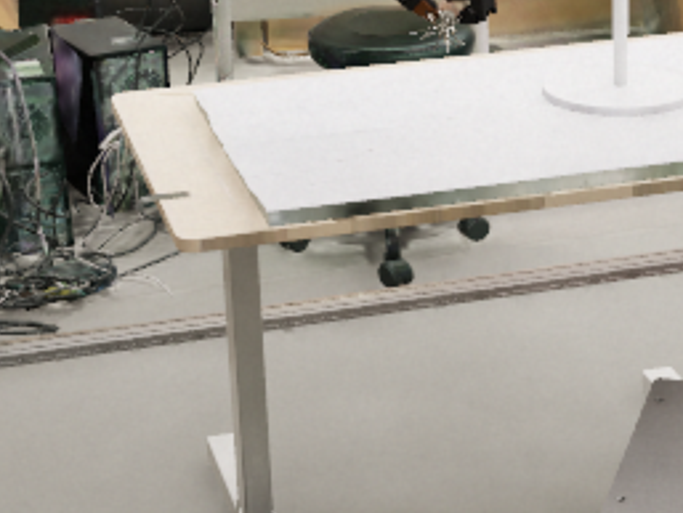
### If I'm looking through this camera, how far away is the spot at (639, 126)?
About 2.53 metres from the camera.

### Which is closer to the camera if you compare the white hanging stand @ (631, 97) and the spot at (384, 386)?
Looks like the white hanging stand @ (631, 97).

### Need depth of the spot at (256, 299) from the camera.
Close to 2.71 metres.

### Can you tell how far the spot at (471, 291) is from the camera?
3.60 metres, roughly.

